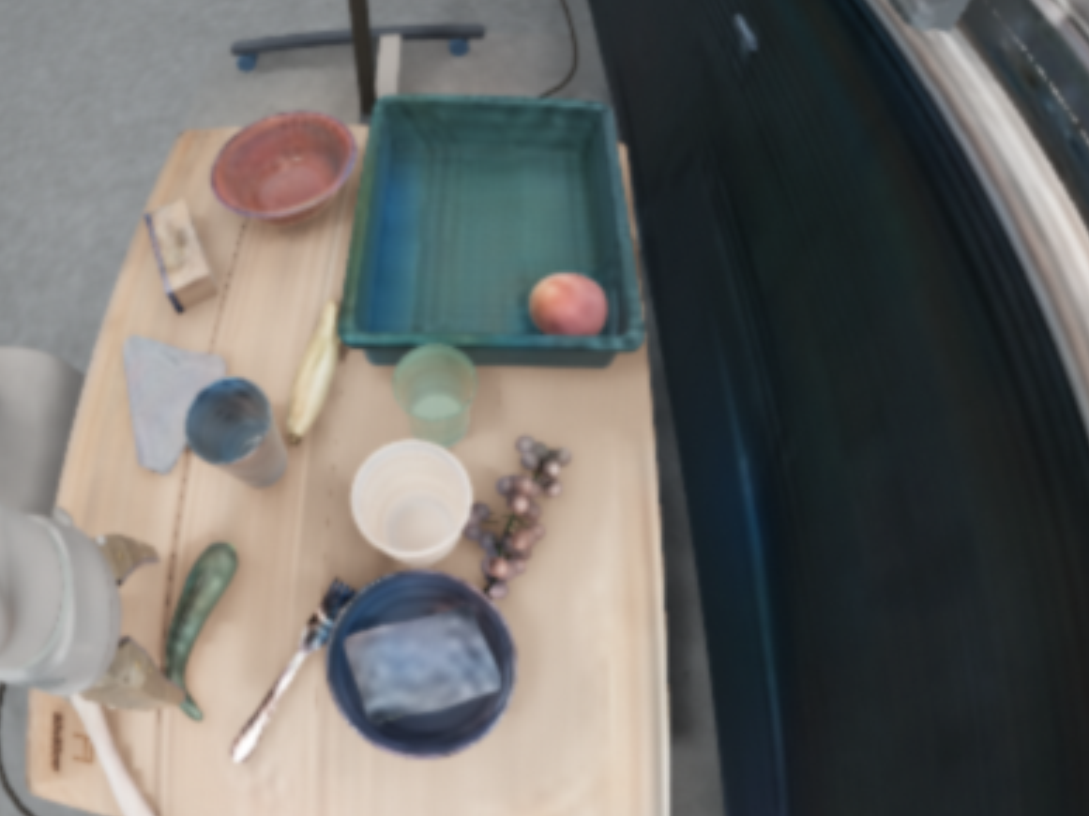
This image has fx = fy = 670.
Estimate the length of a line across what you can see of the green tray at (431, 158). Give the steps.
True size ≈ 26.8 cm
Edge pixels: (352, 228), (629, 233)
Apparent size = √((629 - 352)² + (233 - 228)²) = 277 px
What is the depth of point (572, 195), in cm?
73.7
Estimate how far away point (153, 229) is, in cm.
62.0
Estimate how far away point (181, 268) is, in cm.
60.4
